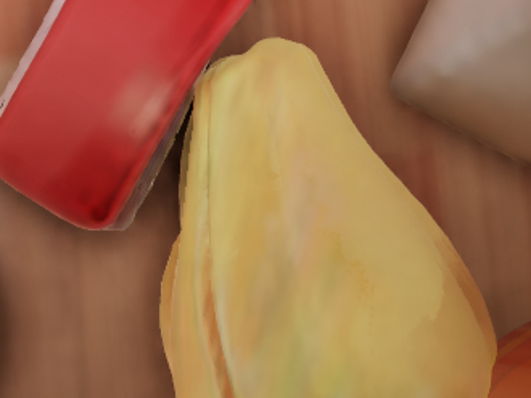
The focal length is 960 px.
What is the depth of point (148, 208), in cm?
18.2
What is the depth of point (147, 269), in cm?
18.1
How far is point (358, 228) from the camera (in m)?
0.142
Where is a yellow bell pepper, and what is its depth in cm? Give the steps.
Pixel: (282, 184)
Opposite edges: (170, 368), (411, 194)
Apparent size = √((411 - 170)² + (368 - 194)²) = 297 px
Real size ≈ 4.9 cm
Depth = focal length · real size / apparent size = 960 · 4.9 / 297 = 15.8 cm
